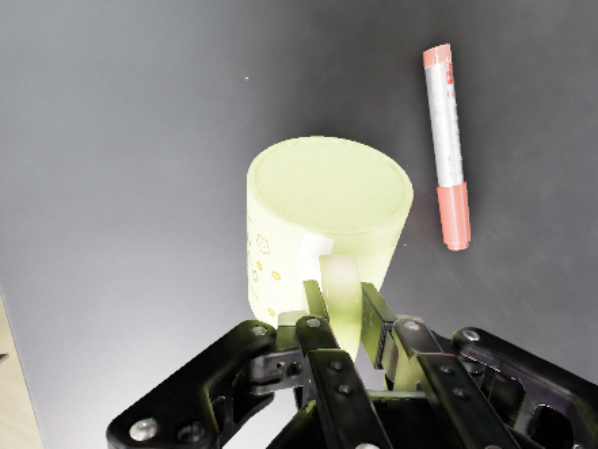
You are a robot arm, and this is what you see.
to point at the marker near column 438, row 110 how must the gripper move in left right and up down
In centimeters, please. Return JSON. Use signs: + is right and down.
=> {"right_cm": 8.3, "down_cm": -8.7}
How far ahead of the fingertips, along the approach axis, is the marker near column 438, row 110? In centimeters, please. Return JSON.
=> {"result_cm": 11.0}
